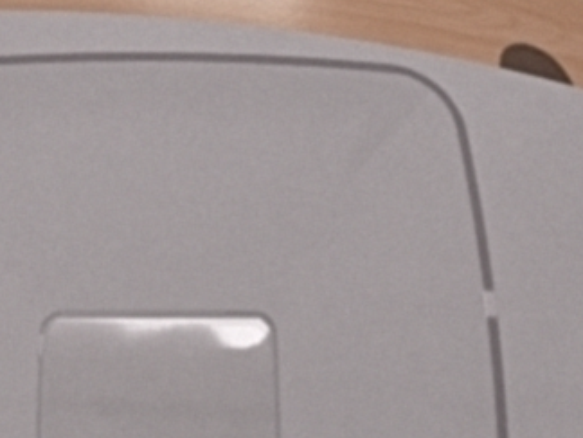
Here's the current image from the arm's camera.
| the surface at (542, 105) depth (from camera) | 31.1 cm |
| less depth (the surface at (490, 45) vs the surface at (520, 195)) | The surface at (520, 195) |
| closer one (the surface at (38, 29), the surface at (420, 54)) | The surface at (38, 29) |
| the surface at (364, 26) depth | 32.3 cm |
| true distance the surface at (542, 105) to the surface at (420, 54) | 6.6 cm |
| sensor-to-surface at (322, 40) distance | 28.9 cm |
